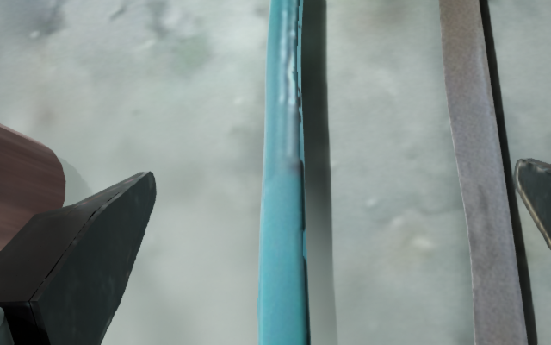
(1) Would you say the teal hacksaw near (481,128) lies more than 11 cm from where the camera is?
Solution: Yes
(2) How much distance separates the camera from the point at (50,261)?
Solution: Roughly 8.4 cm.
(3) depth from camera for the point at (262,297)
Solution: Somewhere near 22.3 cm.
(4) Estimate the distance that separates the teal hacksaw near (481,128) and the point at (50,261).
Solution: 21.5 cm
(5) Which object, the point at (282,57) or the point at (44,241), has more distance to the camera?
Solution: My answer is the point at (282,57).
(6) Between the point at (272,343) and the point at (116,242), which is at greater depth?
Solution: It would be the point at (272,343).
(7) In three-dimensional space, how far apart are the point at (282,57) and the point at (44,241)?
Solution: Close to 18.2 cm.
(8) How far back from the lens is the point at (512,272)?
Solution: 22.5 cm or so.
